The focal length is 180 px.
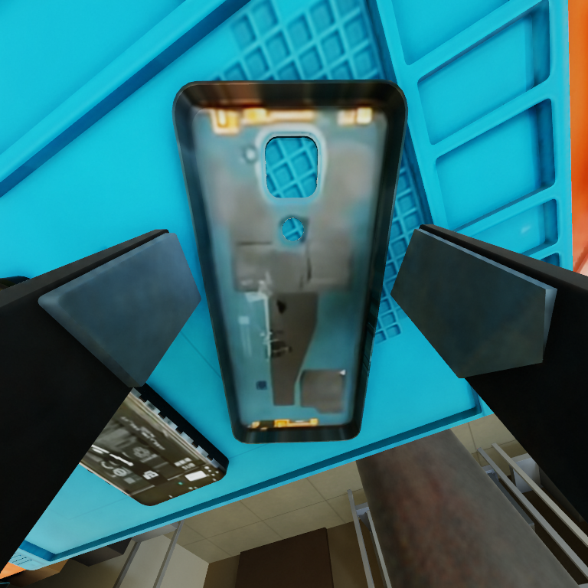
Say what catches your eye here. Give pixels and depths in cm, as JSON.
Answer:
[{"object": "phone back cover", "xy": [281, 356], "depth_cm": 9.5}]

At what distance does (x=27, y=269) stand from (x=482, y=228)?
19.9cm

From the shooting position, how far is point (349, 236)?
75mm

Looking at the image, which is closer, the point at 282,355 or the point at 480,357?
the point at 480,357

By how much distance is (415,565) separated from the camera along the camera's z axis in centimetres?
16.0

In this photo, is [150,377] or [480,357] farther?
[150,377]

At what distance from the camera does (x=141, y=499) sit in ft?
0.406

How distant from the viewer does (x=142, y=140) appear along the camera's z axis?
65 mm

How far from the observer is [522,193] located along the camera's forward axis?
73 mm

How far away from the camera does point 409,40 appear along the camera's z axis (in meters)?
0.057

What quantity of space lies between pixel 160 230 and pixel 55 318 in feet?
0.124

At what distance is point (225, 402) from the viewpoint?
10.7 centimetres

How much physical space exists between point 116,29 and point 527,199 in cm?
15.6

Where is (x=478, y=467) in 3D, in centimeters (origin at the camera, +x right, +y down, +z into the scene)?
(22.0, 20.7, 20.9)

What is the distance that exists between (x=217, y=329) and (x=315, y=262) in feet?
0.182

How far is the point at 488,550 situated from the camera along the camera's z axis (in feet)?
0.482

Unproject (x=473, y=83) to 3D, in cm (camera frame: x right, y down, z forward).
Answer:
(6.2, -7.3, 6.1)

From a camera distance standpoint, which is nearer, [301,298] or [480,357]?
[480,357]
